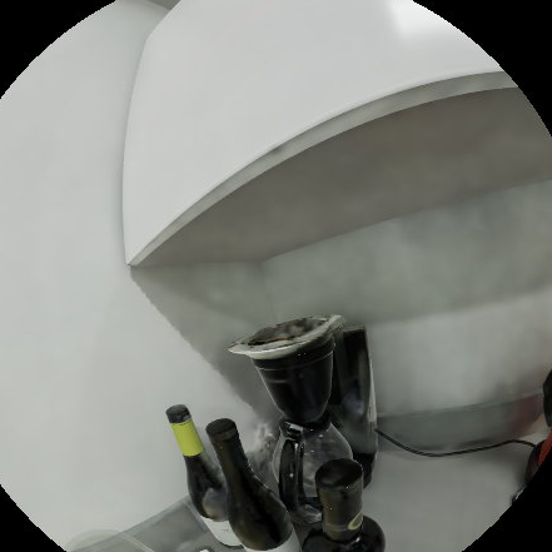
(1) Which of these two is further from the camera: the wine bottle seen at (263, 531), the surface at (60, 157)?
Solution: surface at (60, 157)
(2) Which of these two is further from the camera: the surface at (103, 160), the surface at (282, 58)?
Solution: surface at (103, 160)
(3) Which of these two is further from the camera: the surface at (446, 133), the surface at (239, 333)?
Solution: surface at (239, 333)
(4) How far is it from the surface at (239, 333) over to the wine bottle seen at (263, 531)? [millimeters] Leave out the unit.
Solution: 355
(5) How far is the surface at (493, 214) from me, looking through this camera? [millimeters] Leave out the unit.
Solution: 258
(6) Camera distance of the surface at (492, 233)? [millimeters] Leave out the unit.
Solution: 263
